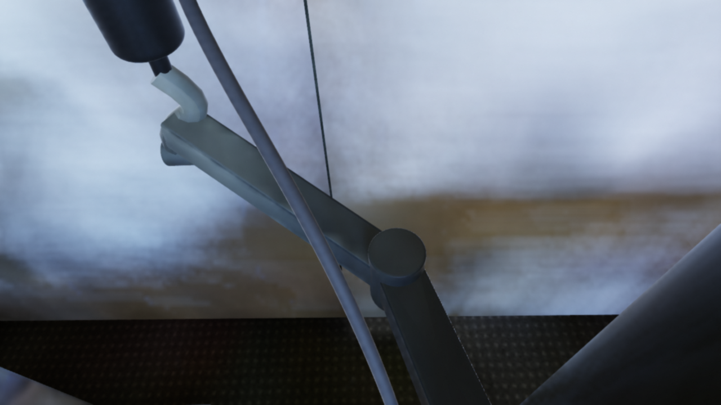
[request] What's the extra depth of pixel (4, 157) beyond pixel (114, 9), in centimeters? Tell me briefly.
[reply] Close to 58.0 centimetres.
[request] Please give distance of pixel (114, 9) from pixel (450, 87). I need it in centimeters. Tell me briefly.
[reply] About 52.1 centimetres, straight-line.
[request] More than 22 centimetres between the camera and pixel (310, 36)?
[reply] yes
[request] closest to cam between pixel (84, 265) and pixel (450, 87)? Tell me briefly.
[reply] Closer: pixel (450, 87)
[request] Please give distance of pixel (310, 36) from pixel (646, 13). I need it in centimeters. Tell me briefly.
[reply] Somewhere around 42.1 centimetres.
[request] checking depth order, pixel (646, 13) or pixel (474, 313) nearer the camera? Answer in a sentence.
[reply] Pixel (646, 13) is closest.
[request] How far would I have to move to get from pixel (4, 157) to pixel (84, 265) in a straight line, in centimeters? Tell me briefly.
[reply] About 37.4 centimetres.
